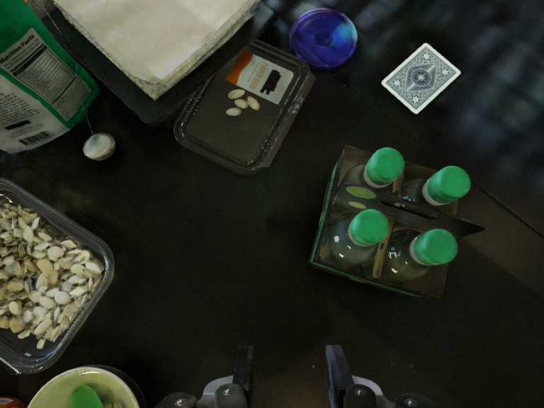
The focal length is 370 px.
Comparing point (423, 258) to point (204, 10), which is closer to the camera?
point (423, 258)

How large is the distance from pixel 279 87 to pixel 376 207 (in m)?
0.24

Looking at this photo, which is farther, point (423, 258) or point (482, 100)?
point (482, 100)

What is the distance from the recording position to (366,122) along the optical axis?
1.535ft

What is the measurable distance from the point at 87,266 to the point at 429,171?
355mm

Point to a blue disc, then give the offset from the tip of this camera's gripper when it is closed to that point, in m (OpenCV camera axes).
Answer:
(331, 32), offset (0.070, -0.315, 0.297)

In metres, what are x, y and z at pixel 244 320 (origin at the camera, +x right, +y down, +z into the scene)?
(-0.032, 0.133, 0.416)

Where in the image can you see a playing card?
[417, 81]

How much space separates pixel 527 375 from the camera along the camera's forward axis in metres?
0.40

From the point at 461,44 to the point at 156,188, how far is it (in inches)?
17.53

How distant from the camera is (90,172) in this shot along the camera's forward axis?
0.46 m

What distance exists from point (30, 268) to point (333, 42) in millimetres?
459

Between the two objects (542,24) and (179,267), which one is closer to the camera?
(179,267)

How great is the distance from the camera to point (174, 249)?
0.43 m

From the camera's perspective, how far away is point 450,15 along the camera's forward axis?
1.645ft

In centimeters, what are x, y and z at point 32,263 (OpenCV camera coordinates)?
(-26.3, 6.5, 40.2)

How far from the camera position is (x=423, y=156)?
1.497ft

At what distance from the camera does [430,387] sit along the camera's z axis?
15.63 inches

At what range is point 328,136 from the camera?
465 millimetres
